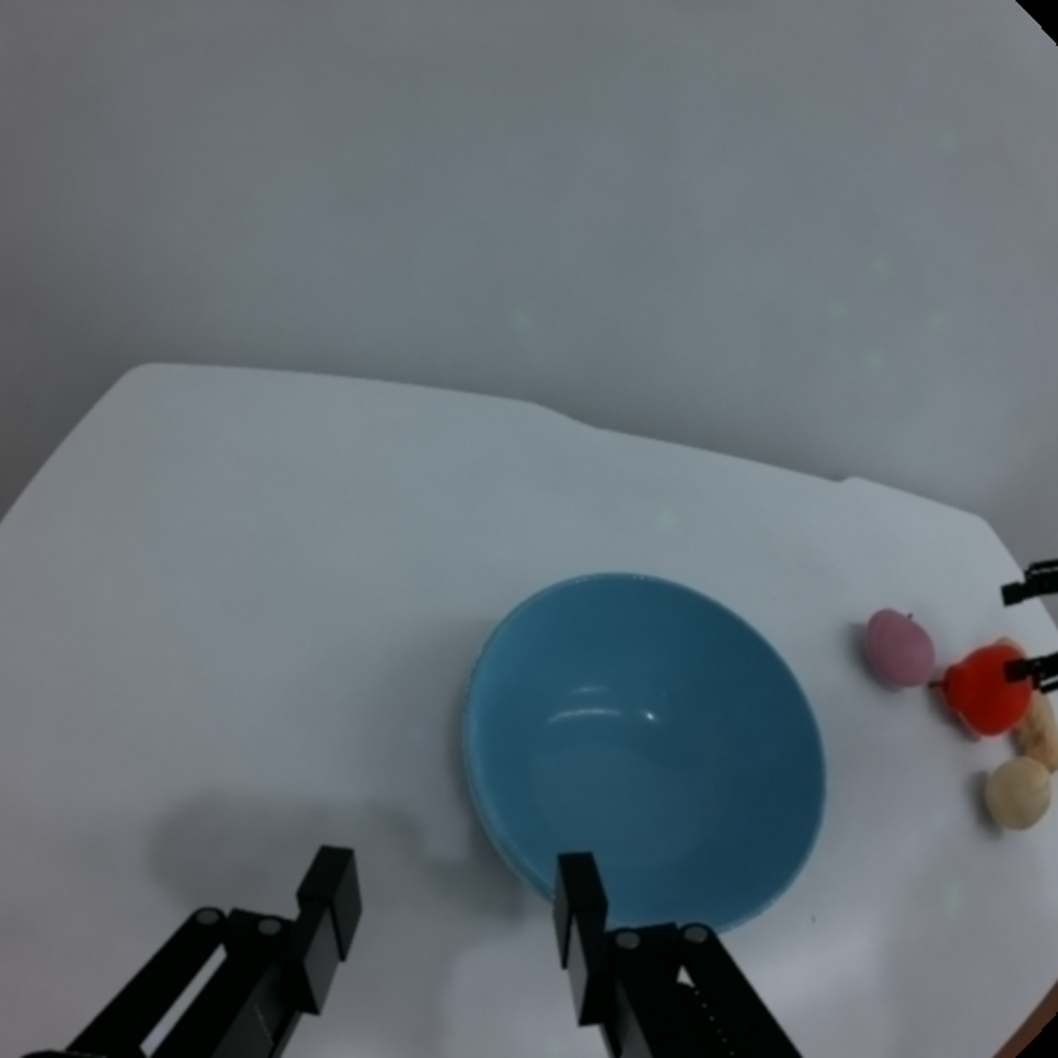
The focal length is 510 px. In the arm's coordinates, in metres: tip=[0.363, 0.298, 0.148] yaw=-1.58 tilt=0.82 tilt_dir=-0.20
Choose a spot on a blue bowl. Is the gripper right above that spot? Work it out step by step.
Blue bowl: pixel (561, 763)
Spot straight below the gripper: (414, 913)
Gap right in the image ~ 0.061 m
Gap up in the image ~ 0.069 m
Image right, in the arm's axes = (cos(yaw), sin(yaw)) = (cos(-1.58), sin(-1.58)) = (-0.009, -1.000)
Image up, in the arm's axes = (-sin(yaw), cos(yaw)) = (1.000, -0.009)
Move = gap right * image right + gap up * image up = 0.061 * (-0.009, -1.000) + 0.069 * (1.000, -0.009) = (0.068, -0.062) m
Goal = tip + move = (0.363, 0.298) + (0.068, -0.062) = (0.431, 0.236) m
Length of the move = sqrt(0.068**2 + (-0.062)**2) = 0.092 m
Lined up (within 0.02 m)? 0.092 >= 0.02, so no
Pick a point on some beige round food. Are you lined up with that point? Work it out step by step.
Beige round food: pixel (1001, 796)
Spot straight below the gripper: (414, 913)
Gap right in the image ~ 0.398 m
Gap up in the image ~ -0.002 m
Image right, in the arm's axes = (cos(yaw), sin(yaw)) = (cos(-1.58), sin(-1.58)) = (-0.009, -1.000)
Image up, in the arm's axes = (-sin(yaw), cos(yaw)) = (1.000, -0.009)
Move = gap right * image right + gap up * image up = 0.398 * (-0.009, -1.000) + (-0.002) * (1.000, -0.009) = (-0.006, -0.398) m
Goal = tip + move = (0.363, 0.298) + (-0.006, -0.398) = (0.357, -0.100) m
Length of the move = sqrt((-0.006)**2 + (-0.398)**2) = 0.398 m
Lined up (within 0.02 m)? 0.398 >= 0.02, so no
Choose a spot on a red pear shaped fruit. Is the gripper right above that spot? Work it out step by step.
Red pear shaped fruit: pixel (976, 695)
Spot straight below the gripper: (414, 913)
Gap right in the image ~ 0.405 m
Gap up in the image ~ 0.082 m
Image right, in the arm's axes = (cos(yaw), sin(yaw)) = (cos(-1.58), sin(-1.58)) = (-0.009, -1.000)
Image up, in the arm's axes = (-sin(yaw), cos(yaw)) = (1.000, -0.009)
Move = gap right * image right + gap up * image up = 0.405 * (-0.009, -1.000) + 0.082 * (1.000, -0.009) = (0.078, -0.406) m
Goal = tip + move = (0.363, 0.298) + (0.078, -0.406) = (0.441, -0.108) m
Length of the move = sqrt(0.078**2 + (-0.406)**2) = 0.413 m
Lined up (within 0.02 m)? 0.413 >= 0.02, so no
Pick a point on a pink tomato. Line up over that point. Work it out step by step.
Pink tomato: pixel (893, 634)
Spot straight below the gripper: (414, 913)
Gap right in the image ~ 0.313 m
Gap up in the image ~ 0.136 m
Image right, in the arm's axes = (cos(yaw), sin(yaw)) = (cos(-1.58), sin(-1.58)) = (-0.009, -1.000)
Image up, in the arm's axes = (-sin(yaw), cos(yaw)) = (1.000, -0.009)
Move = gap right * image right + gap up * image up = 0.313 * (-0.009, -1.000) + 0.136 * (1.000, -0.009) = (0.133, -0.314) m
Goal = tip + move = (0.363, 0.298) + (0.133, -0.314) = (0.496, -0.016) m
Length of the move = sqrt(0.133**2 + (-0.314)**2) = 0.341 m
Lined up already (within 0.02 m)? 0.341 >= 0.02, so no
